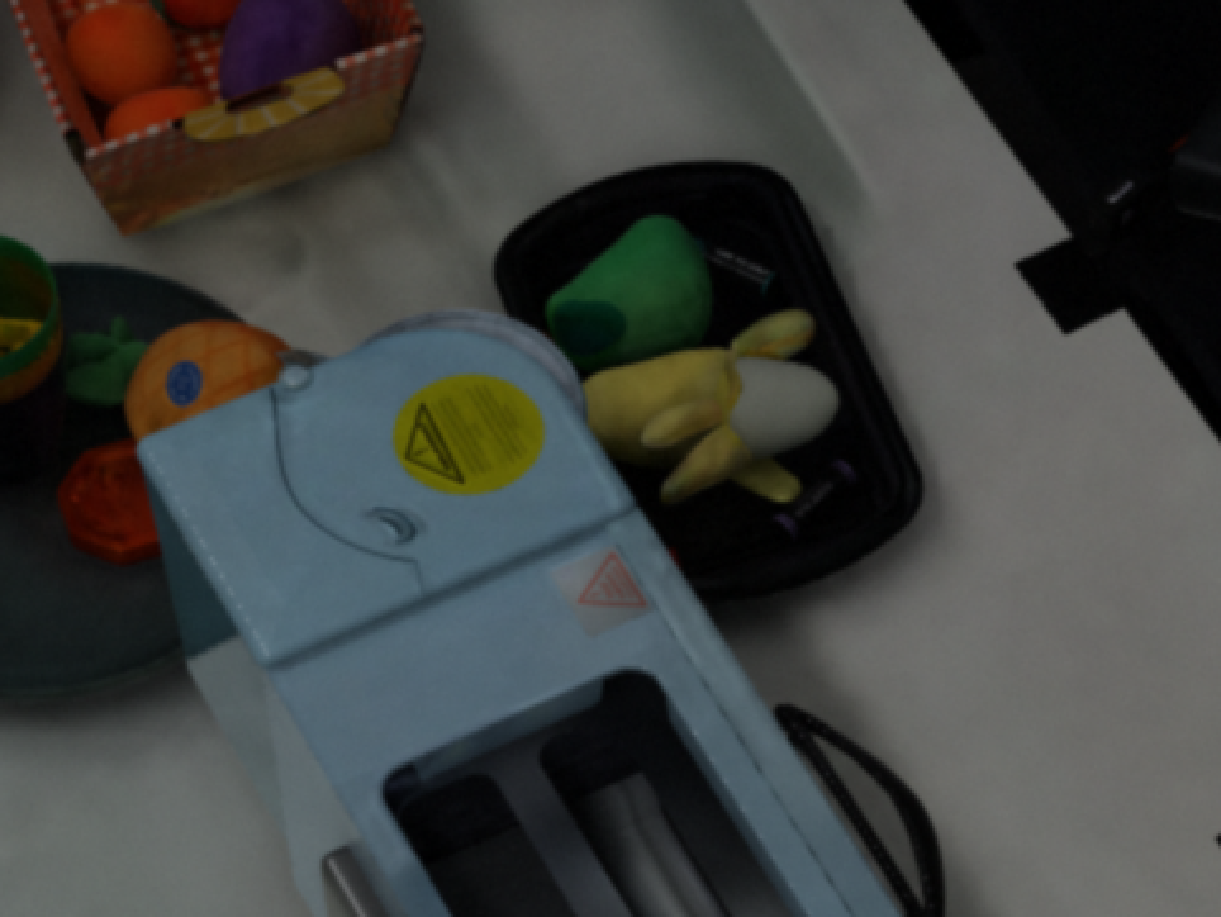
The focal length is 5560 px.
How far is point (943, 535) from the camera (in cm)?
261.0
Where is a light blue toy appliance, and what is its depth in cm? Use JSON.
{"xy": [404, 718], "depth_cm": 232.1}
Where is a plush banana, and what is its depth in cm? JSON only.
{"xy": [740, 426], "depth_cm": 258.6}
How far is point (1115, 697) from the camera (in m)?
2.555
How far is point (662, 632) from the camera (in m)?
2.342
